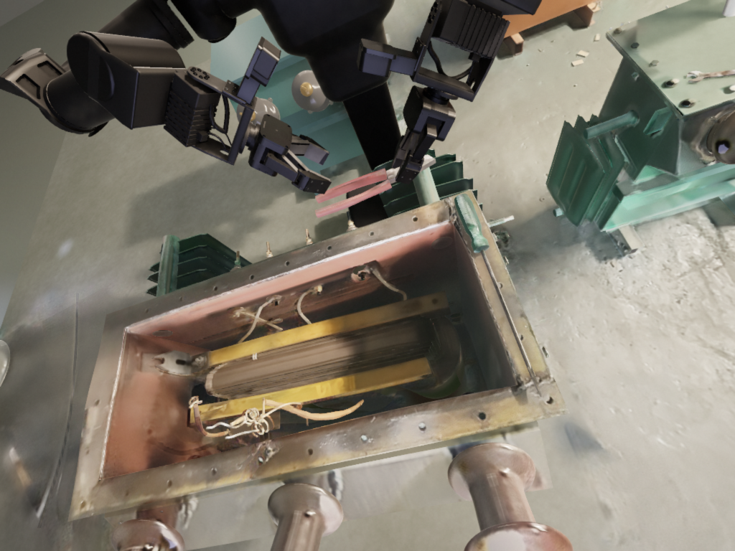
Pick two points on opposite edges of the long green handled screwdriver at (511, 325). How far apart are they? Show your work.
Real size ≈ 37.7 cm
Opposite edges: (459, 194), (540, 396)
Apparent size = √((540 - 459)² + (396 - 194)²) = 218 px
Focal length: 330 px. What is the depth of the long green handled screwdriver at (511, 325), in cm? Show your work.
Distance from the camera = focal length × real size / apparent size = 330 × 37.7 / 218 = 57.1 cm
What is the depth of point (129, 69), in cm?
38.6
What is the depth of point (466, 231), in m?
0.61
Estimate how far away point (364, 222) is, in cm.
165.2
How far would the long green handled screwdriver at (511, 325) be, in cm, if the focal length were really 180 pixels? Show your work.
Distance from the camera = focal length × real size / apparent size = 180 × 37.7 / 218 = 31.1 cm
